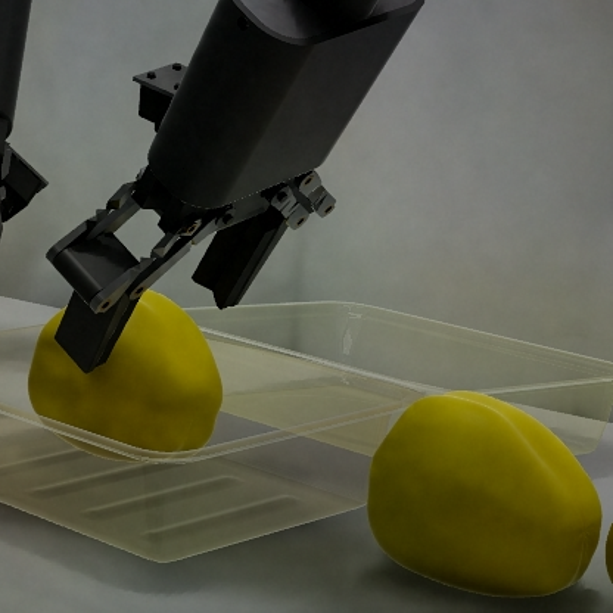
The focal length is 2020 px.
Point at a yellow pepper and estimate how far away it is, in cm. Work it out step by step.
Location: (489, 529)
Edge pixels: (374, 453), (598, 543)
Size in pixels = sqrt((598 - 374)^2 + (543 - 453)^2) = 241 px
Physical size ≈ 9.1 cm
Distance = focal length * physical size / size in pixels = 2020 * 9.1 / 241 = 76.3 cm
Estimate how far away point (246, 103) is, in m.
0.773
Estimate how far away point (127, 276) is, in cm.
81.7
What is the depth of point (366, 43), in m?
0.792
